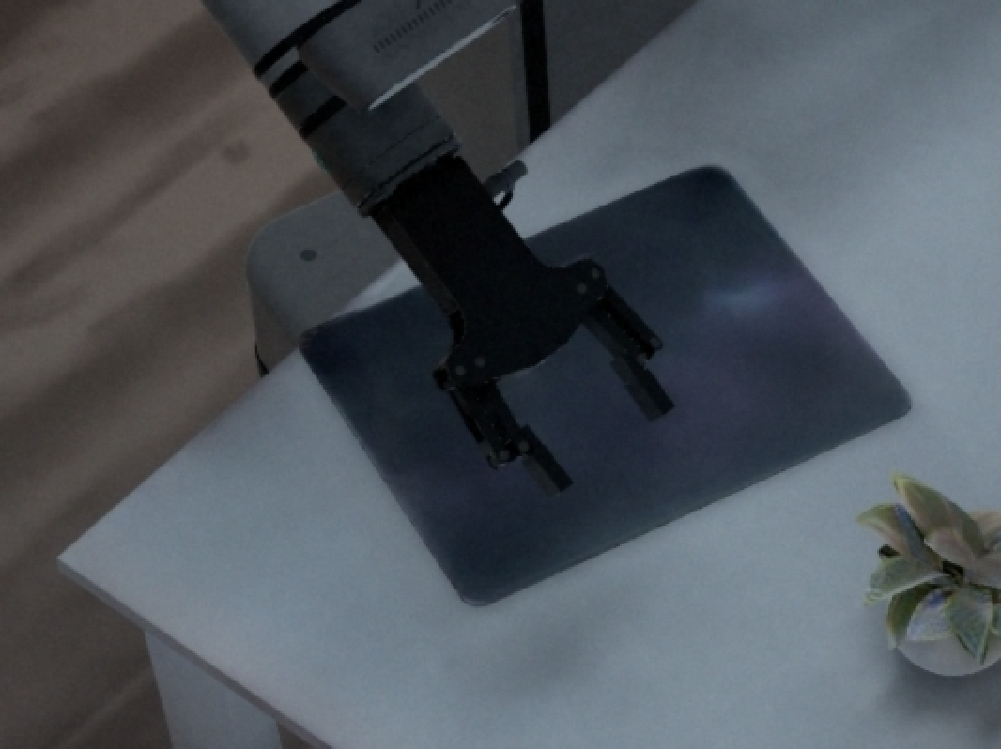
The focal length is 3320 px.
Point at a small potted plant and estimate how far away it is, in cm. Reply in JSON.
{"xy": [979, 567], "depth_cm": 155.7}
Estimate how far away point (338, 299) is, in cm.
242.0
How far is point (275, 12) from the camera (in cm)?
145.4
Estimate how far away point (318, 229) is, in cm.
246.8
